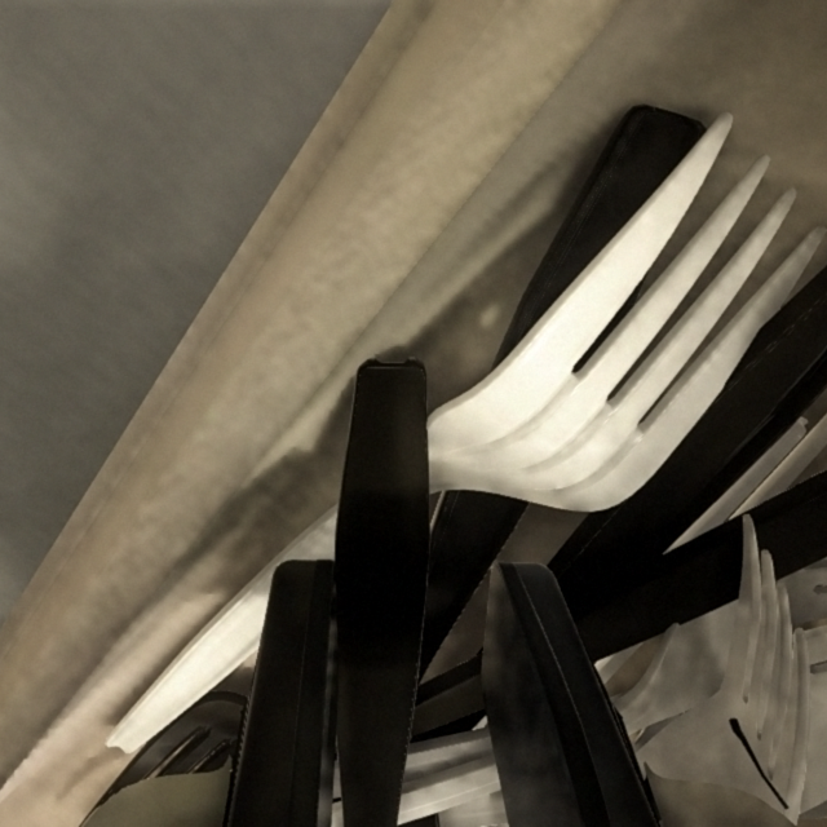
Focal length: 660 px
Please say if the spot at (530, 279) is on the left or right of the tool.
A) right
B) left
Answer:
A
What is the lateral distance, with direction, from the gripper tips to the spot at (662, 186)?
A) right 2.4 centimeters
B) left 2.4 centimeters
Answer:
A
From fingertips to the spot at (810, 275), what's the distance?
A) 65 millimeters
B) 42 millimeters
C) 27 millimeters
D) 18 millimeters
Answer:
A
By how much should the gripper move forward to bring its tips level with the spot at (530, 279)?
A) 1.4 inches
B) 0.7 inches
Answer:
B
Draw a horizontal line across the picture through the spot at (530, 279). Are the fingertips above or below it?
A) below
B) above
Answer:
A
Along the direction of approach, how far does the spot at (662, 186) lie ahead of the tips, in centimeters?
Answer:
0.5 centimeters
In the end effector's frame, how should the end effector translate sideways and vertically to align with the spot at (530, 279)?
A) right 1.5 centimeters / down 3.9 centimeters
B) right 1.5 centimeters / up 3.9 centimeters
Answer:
B
